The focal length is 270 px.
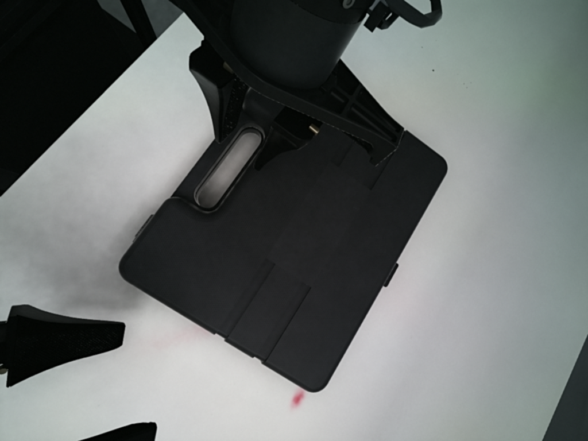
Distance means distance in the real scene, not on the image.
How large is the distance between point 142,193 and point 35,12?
26.2 centimetres

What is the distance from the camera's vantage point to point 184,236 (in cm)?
23.1

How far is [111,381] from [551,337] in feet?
1.701

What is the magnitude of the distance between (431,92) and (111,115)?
38.3cm

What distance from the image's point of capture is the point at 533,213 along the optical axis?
0.365 metres

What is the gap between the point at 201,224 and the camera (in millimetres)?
234

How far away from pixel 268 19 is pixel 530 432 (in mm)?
510

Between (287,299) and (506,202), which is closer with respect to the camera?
(287,299)

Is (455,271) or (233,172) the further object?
(455,271)

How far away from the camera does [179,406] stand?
0.265m

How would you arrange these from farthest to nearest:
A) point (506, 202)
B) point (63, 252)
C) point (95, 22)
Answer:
point (95, 22), point (506, 202), point (63, 252)

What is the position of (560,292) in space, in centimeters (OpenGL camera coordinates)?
(35.7, -9.7, -36.1)

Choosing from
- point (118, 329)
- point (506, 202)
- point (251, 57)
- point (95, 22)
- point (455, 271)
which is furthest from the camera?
point (95, 22)

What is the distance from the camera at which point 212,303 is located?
9.09 inches

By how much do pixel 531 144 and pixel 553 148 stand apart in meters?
0.038

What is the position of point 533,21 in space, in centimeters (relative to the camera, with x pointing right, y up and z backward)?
(35.5, 29.4, -39.9)

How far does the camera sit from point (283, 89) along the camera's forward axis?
0.429 ft

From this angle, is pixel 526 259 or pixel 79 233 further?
pixel 526 259

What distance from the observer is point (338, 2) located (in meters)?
0.101

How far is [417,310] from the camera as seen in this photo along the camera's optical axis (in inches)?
12.62

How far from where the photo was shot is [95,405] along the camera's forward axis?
25.2cm

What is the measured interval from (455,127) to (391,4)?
0.335 metres

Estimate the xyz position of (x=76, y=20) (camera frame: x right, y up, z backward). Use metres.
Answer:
(-0.416, 0.381, -0.514)
